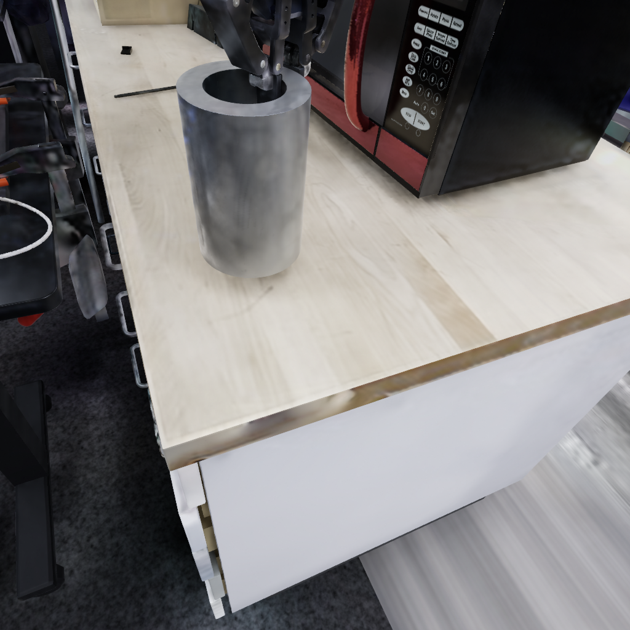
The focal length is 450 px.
The vector from the spot at pixel (x=483, y=555) to the cylinder at (x=261, y=150) has a length of 116.2 cm.
Of the cylinder at (x=261, y=150) and the spot at pixel (x=526, y=466), the more remote from the camera is the spot at pixel (x=526, y=466).
From the lens, the spot at pixel (x=590, y=513) is about 122.5 cm away.
Relative to the camera, the spot at pixel (x=483, y=555) sits at a depth of 112.6 cm.
The estimated depth of the spot at pixel (x=80, y=176) from the camera is 72.0 cm.
